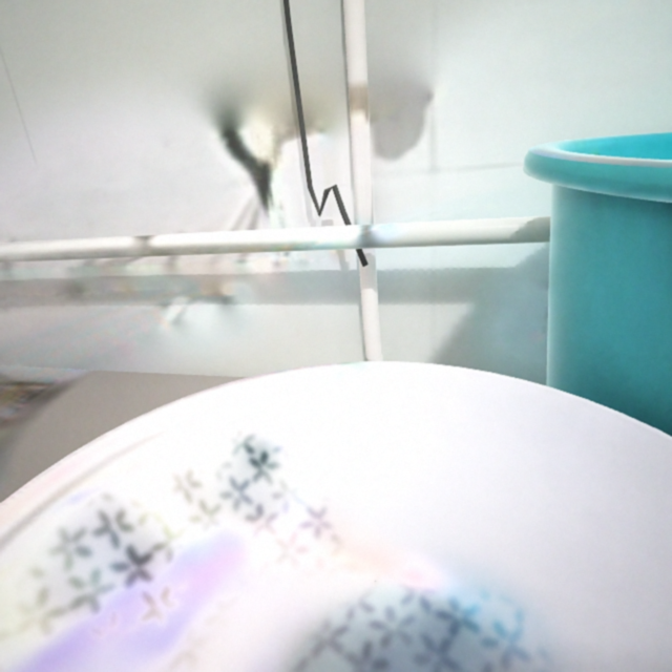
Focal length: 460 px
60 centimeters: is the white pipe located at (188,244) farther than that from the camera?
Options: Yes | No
No

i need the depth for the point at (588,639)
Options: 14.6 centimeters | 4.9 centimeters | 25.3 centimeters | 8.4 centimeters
14.6 centimeters

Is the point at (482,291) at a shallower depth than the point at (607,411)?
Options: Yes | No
No

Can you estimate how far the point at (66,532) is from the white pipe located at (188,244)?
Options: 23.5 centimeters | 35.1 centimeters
35.1 centimeters

